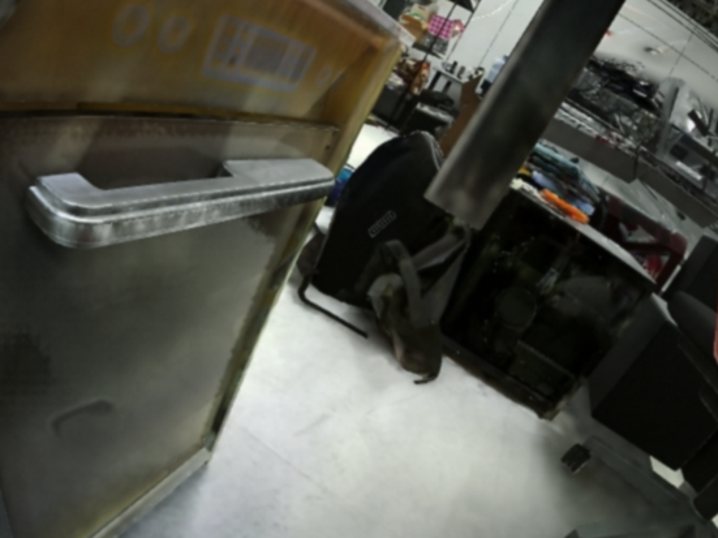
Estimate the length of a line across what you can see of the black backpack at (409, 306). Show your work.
Real span ~ 32.6 cm
Edges: (397, 358), (432, 212)
Span in pixels = sqrt((432 - 397)**2 + (358 - 212)**2) = 150 px
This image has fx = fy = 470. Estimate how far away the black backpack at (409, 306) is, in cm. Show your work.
Distance from the camera = focal length * real span / span in pixels = 470 * 32.6 / 150 = 102.1 cm
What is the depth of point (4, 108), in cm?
38.7
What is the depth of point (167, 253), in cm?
26.8
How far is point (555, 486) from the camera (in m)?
0.892
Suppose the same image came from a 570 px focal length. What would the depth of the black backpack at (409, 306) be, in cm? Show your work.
Distance from the camera = focal length * real span / span in pixels = 570 * 32.6 / 150 = 123.9 cm
